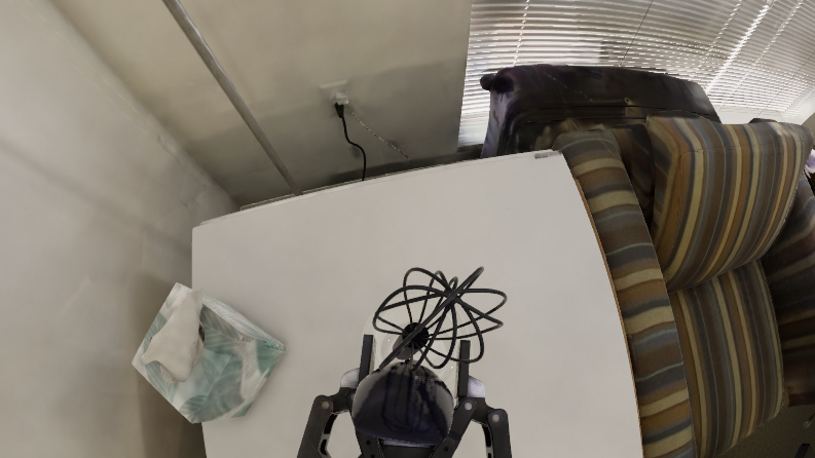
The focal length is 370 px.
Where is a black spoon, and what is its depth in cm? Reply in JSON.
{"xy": [396, 410], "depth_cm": 15.9}
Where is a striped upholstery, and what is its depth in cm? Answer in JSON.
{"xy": [701, 172], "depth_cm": 42.1}
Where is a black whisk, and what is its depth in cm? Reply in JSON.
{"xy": [420, 333], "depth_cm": 27.9}
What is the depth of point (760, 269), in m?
0.604
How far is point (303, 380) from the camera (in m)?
0.463
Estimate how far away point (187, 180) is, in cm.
90.8
